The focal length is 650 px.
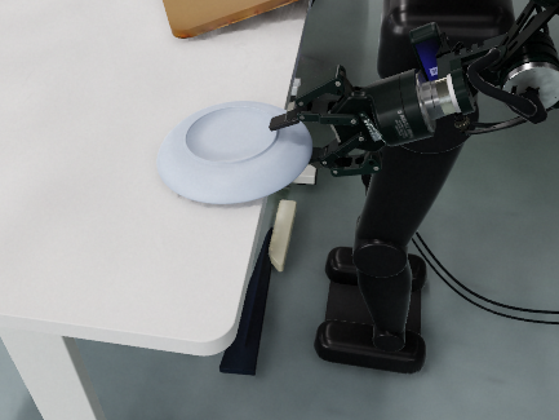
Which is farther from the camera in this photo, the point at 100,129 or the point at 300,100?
the point at 100,129

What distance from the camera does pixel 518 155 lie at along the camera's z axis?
78.72 inches

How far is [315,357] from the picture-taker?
1.494m

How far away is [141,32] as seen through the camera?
1079mm

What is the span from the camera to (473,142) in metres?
2.047

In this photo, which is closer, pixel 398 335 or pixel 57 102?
pixel 57 102

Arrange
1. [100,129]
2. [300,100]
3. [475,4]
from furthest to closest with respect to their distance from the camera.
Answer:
[475,4], [100,129], [300,100]

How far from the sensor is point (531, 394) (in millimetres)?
1436

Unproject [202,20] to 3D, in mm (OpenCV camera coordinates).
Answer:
(-130, -304, 1047)

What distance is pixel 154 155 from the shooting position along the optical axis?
0.839 meters

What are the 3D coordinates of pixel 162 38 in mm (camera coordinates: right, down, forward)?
(-198, -283, 1063)

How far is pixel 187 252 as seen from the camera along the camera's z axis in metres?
0.712

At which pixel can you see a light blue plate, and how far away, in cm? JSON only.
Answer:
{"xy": [198, 154], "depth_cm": 78.9}

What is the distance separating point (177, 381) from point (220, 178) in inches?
32.19

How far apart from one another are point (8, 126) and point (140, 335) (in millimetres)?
441

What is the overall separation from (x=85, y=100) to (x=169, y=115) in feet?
0.462

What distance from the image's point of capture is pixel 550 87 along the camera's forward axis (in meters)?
0.680

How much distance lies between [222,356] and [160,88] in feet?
2.450
